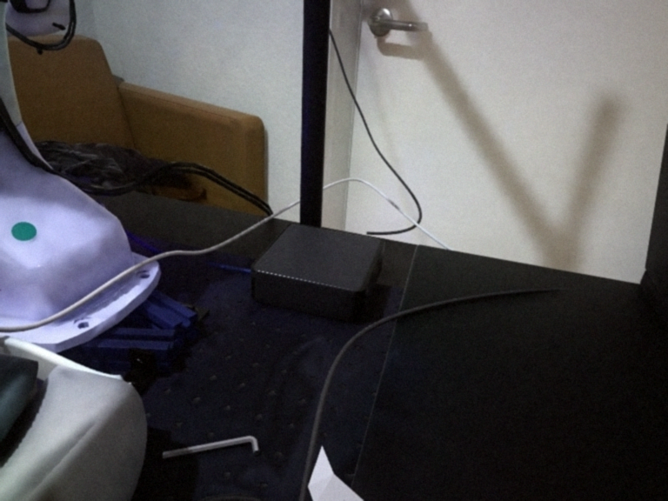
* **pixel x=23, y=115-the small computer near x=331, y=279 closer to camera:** The small computer near x=331, y=279
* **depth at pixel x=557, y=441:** 0.25 meters
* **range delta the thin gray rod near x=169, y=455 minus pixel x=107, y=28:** -1.36 meters
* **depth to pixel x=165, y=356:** 0.37 meters
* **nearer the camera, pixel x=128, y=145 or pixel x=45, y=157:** Pixel x=45, y=157
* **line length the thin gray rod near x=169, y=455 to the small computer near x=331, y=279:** 0.21 meters
